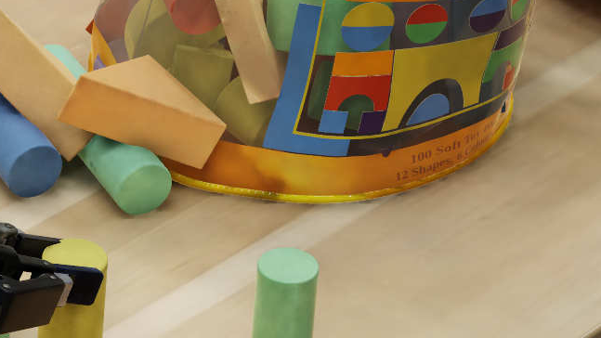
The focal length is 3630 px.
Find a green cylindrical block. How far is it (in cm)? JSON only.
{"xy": [277, 312], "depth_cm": 214.2}
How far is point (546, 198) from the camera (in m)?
2.35
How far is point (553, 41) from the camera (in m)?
2.51
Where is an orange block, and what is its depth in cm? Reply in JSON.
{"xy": [101, 97], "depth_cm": 227.9}
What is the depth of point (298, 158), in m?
2.31
